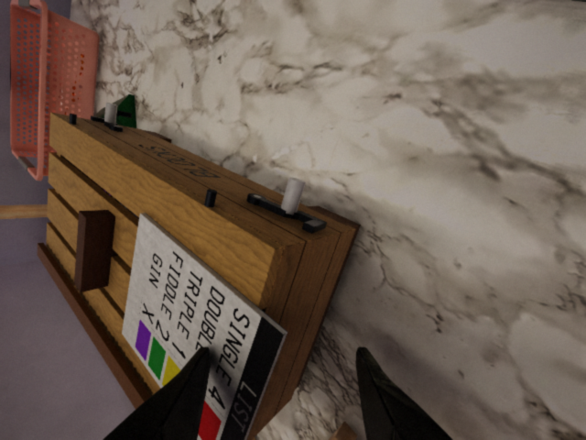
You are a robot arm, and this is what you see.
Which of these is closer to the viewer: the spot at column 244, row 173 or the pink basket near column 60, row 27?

spot at column 244, row 173

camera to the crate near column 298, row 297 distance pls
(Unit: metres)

0.188

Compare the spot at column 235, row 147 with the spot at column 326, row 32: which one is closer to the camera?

spot at column 326, row 32

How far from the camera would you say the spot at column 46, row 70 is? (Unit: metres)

0.457

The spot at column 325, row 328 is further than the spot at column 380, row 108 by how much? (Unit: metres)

0.046

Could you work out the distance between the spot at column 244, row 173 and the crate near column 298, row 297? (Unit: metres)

0.180

